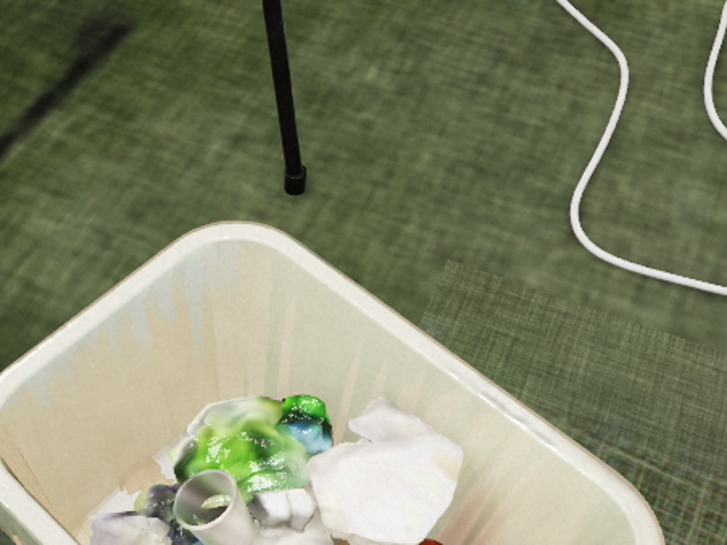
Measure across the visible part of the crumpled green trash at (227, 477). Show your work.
Physical size ~ 11.2 cm
Edges: (184, 527), (300, 395)
Size in the image = sqrt((300 - 184)**2 + (527 - 395)**2) = 176 px
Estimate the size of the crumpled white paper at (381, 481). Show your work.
Physical size ~ 7.1 cm
Edges: (335, 446), (436, 522)
Size in the image = sqrt((436 - 335)**2 + (522 - 446)**2) = 126 px
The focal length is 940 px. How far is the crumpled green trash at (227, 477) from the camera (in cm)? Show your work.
Distance = focal length * physical size / size in the image = 940 * 11.2 / 176 = 59.8 cm
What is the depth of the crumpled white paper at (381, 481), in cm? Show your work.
Distance = focal length * physical size / size in the image = 940 * 7.1 / 126 = 53.0 cm
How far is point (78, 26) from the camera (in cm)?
124.6
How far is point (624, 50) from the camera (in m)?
1.222
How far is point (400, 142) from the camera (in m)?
1.131
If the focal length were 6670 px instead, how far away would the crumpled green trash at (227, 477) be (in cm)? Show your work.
Distance = focal length * physical size / size in the image = 6670 * 11.2 / 176 = 424.5 cm
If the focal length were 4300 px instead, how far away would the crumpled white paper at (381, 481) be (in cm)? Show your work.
Distance = focal length * physical size / size in the image = 4300 * 7.1 / 126 = 242.3 cm
